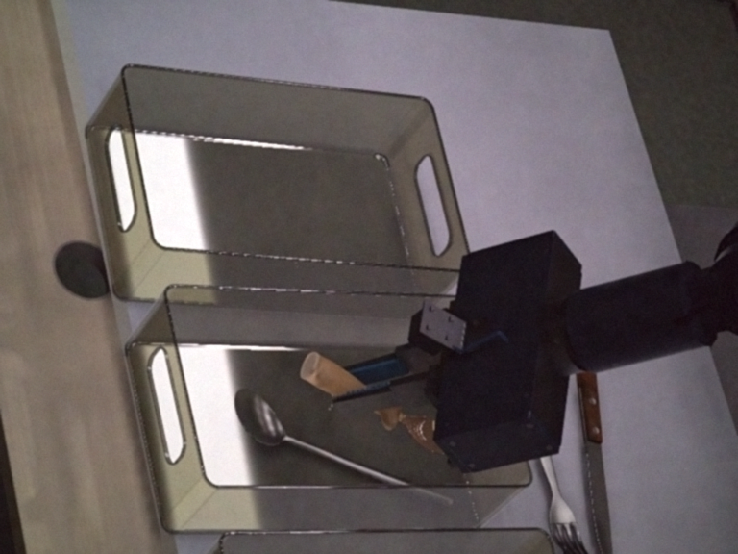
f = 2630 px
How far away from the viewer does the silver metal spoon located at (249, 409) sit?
1.84 m
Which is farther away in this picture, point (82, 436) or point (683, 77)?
point (683, 77)
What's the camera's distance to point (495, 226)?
2.06 m
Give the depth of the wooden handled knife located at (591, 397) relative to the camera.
2.00 m
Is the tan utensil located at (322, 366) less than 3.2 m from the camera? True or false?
true
